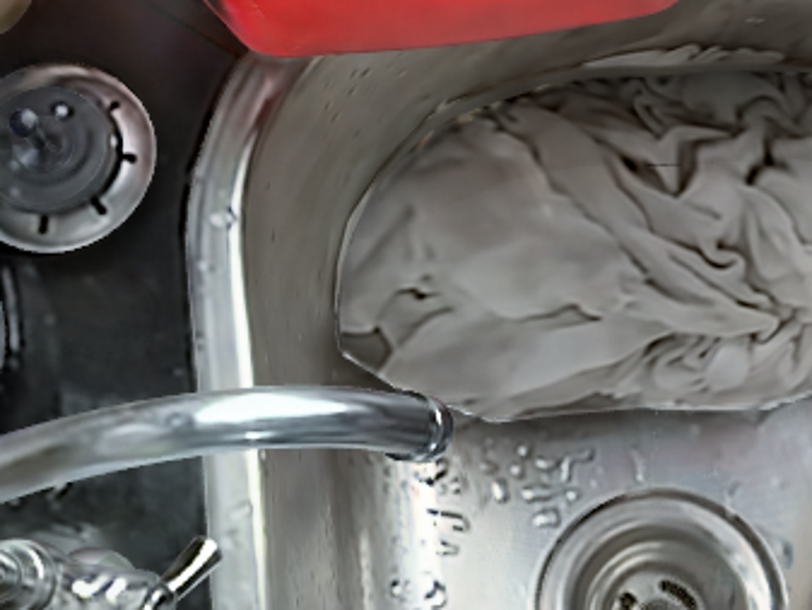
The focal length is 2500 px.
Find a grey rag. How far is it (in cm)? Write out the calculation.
Pixel: (810, 271)
Edge pixels: (652, 77), (667, 409)
Apparent span = √((667 - 652)² + (409 - 77)²) = 332 px
Physical span ≈ 13.5 cm
Depth = focal length · physical span / apparent span = 2500 · 13.5 / 332 = 101.7 cm
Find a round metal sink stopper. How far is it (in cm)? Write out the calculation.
Pixel: (22, 150)
Edge pixels: (12, 72), (96, 239)
Apparent span = √((96 - 12)² + (239 - 72)²) = 187 px
Physical span ≈ 6.7 cm
Depth = focal length · physical span / apparent span = 2500 · 6.7 / 187 = 89.6 cm
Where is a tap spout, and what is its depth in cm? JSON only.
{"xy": [430, 420], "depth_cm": 66.4}
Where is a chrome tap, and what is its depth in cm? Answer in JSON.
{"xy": [71, 608], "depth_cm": 77.1}
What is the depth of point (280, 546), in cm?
84.5
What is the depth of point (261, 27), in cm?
81.6
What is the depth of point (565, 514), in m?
1.025
